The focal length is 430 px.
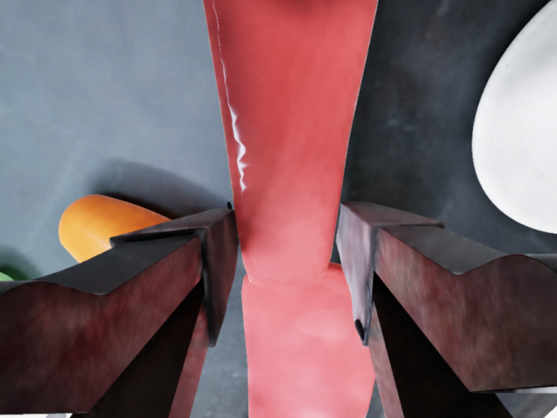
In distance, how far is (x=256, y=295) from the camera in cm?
11.2

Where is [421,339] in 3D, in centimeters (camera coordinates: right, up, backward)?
(2.4, -2.2, -7.2)

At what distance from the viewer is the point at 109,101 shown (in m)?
0.150

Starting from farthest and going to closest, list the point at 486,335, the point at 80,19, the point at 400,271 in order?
the point at 80,19, the point at 400,271, the point at 486,335

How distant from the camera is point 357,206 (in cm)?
9.0

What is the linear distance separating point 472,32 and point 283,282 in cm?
10.0

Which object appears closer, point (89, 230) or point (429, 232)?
point (429, 232)

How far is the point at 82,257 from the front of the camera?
6.01 inches

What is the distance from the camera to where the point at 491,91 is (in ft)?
0.443

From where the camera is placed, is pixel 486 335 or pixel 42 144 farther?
pixel 42 144

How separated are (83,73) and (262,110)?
3.70 inches

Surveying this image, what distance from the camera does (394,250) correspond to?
6.5cm

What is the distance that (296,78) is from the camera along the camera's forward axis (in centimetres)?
7.7

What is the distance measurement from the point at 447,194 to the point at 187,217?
11.7cm

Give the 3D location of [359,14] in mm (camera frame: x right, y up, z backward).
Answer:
(13, 33, -71)

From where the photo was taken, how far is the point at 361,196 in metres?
0.170

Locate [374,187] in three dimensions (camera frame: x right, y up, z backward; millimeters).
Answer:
(37, 8, -168)

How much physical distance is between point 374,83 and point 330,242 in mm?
71

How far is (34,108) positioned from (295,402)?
133 millimetres

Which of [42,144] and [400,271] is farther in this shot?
[42,144]

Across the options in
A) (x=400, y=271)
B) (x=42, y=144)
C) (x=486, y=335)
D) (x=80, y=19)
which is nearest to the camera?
(x=486, y=335)

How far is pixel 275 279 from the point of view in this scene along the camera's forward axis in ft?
0.343

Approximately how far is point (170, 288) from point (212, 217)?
0.026 m
